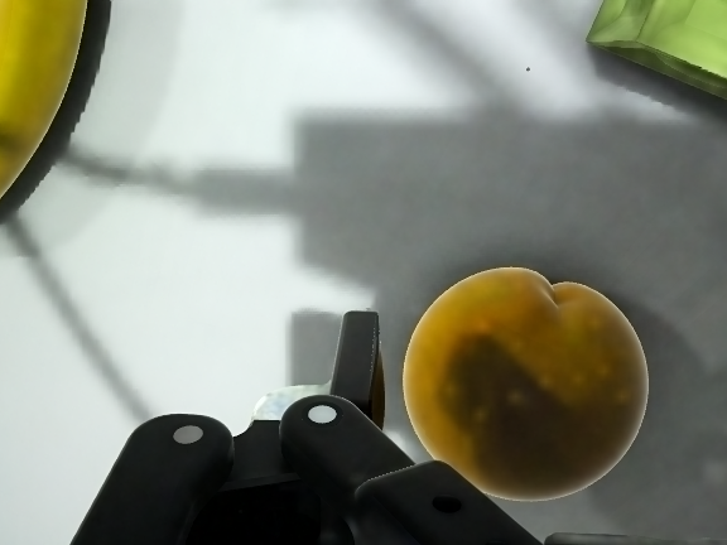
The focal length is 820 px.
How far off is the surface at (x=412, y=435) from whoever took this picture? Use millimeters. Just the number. 245
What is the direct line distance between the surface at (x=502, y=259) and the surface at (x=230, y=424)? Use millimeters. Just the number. 96
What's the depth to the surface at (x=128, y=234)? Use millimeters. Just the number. 234
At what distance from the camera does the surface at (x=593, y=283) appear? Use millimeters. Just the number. 228
